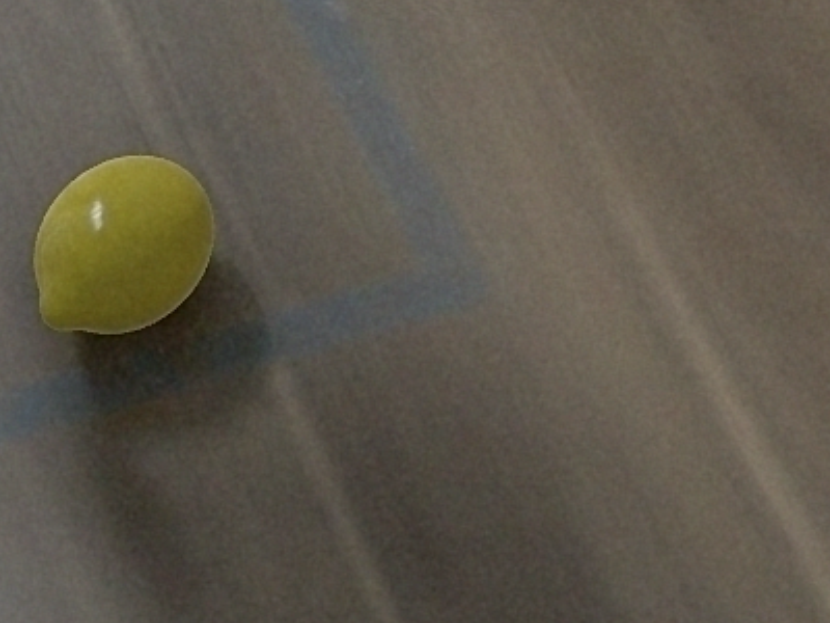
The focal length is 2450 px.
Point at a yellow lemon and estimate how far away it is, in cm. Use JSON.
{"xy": [86, 241], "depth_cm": 93.0}
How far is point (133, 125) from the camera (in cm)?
103.3
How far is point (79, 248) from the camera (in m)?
0.930
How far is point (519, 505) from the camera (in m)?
0.971
